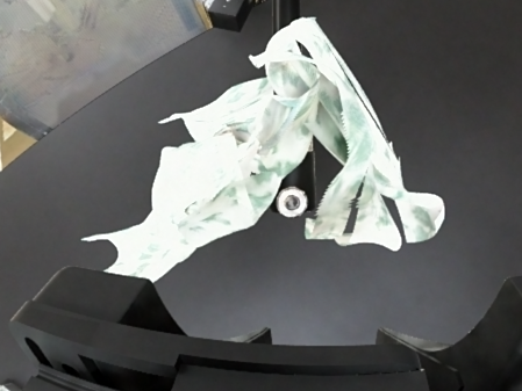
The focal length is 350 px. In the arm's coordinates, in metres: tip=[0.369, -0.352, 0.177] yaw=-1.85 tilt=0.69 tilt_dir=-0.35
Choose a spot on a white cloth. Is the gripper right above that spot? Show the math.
White cloth: at (230, 125)
Spot straight below the gripper: (311, 297)
Gap right in the picture: about -0.059 m
Gap up in the picture: about 0.122 m
Picture right, in the arm's axes = (cos(yaw), sin(yaw)) = (cos(-1.85), sin(-1.85)) = (-0.276, -0.961)
Picture up, in the arm's axes = (-sin(yaw), cos(yaw)) = (0.961, -0.276)
Move = gap right * picture right + gap up * picture up = -0.059 * (-0.276, -0.961) + 0.122 * (0.961, -0.276) = (0.134, 0.023) m
Target = tip + move = (0.369, -0.352) + (0.134, 0.023) = (0.503, -0.329) m
Distance to move = sqrt(0.134^2 + 0.023^2) = 0.136 m
Lined up (within 0.02 m)? 0.136 >= 0.02, so no
